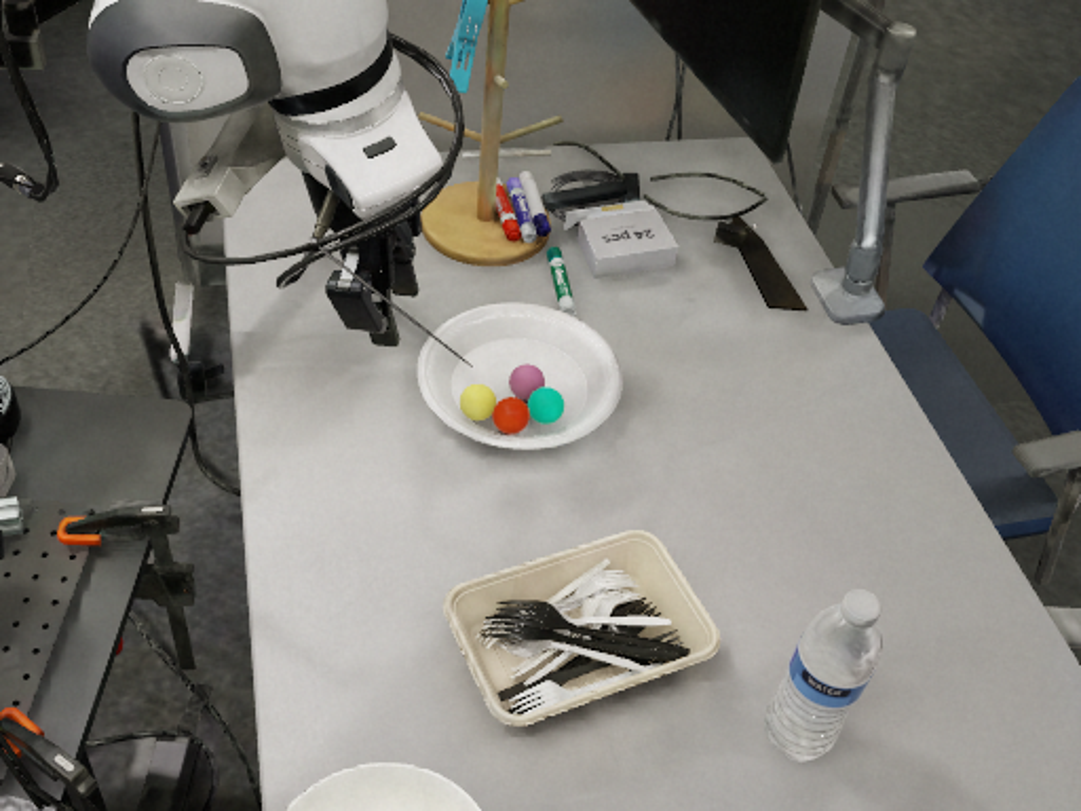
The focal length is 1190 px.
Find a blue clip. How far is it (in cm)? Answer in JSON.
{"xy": [469, 9], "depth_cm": 130.6}
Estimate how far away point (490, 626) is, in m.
1.088
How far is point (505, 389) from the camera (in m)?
1.325
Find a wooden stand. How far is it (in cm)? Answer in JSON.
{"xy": [473, 203], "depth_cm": 154.4}
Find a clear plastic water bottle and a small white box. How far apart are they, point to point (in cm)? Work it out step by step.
Clear plastic water bottle: at (807, 729), depth ~ 99.2 cm
Small white box: at (604, 248), depth ~ 147.5 cm
Gap in the image plane ~ 48.6 cm
Depth gap = 147.5 - 99.2 = 48.3 cm
Straight-line distance = sqrt(gap in the image plane**2 + depth gap**2) = sqrt(48.6**2 + 48.3**2) = 68.5 cm
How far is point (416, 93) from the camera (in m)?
2.205
